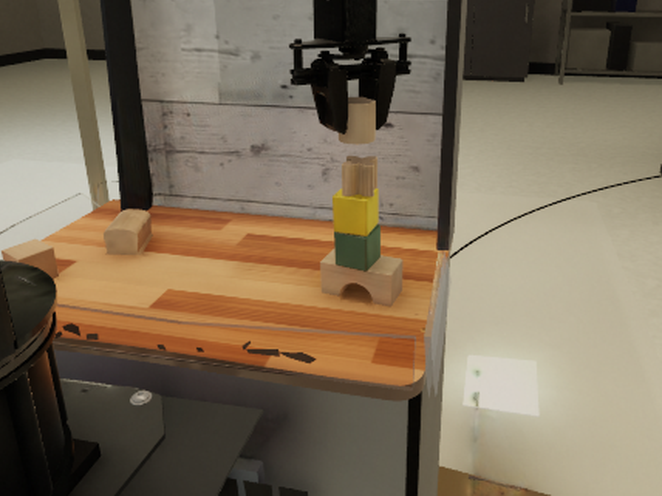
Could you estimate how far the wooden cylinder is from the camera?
43.0cm
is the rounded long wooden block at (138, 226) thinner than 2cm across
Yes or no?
No
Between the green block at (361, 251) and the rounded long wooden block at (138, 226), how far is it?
23.5cm
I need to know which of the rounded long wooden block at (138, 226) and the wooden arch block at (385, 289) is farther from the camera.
The rounded long wooden block
